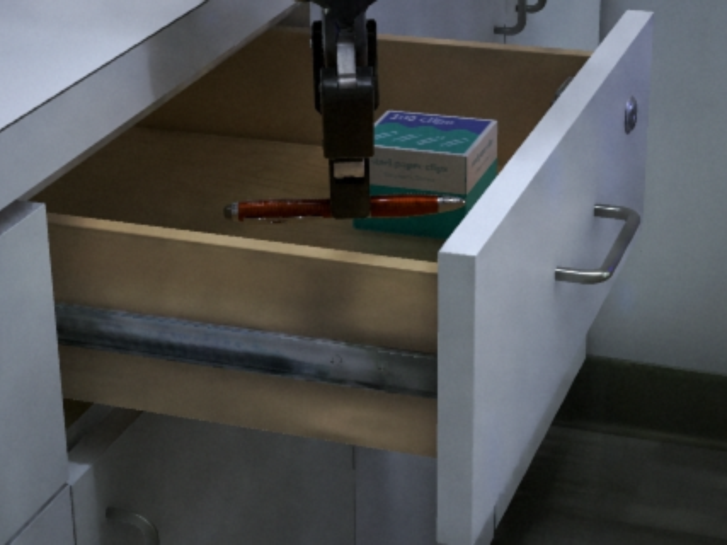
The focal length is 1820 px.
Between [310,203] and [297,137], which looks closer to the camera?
[310,203]

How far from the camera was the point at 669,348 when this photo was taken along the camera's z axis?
231.8 centimetres

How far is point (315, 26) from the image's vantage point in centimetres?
99.3

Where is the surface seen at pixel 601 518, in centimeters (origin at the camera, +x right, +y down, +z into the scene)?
(28.6, 29.6, 218.6)

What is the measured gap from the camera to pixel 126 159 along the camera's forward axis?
1.274 meters

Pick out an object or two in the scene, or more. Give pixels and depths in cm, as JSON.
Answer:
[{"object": "red pen", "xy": [298, 213], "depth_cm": 101.8}]

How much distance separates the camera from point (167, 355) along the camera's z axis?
95.0 centimetres

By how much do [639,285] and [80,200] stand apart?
4.007 ft

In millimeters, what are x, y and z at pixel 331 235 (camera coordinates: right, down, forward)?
(-20, -23, 1140)

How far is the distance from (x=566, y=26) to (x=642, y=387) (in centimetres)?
56.7

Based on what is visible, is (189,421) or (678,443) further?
(678,443)

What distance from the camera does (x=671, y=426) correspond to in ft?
7.723

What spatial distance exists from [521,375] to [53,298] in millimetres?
252

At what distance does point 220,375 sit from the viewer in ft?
3.118

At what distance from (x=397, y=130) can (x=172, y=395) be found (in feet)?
0.886

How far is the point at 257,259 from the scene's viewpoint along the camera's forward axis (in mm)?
916

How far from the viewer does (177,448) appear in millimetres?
1103

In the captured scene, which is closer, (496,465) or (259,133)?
(496,465)
